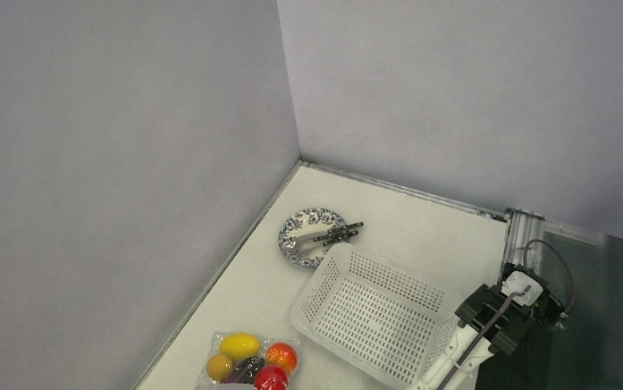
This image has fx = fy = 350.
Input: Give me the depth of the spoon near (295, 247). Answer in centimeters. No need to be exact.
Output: Around 107 cm.
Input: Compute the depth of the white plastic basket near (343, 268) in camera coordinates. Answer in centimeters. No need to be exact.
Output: The camera is 99 cm from the white plastic basket near (343, 268).
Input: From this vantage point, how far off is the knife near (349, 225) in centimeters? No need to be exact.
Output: The depth is 107 cm.
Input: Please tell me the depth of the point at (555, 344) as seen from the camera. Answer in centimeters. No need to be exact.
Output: 83 cm, roughly.
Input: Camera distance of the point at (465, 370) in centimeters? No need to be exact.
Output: About 54 cm from the camera.
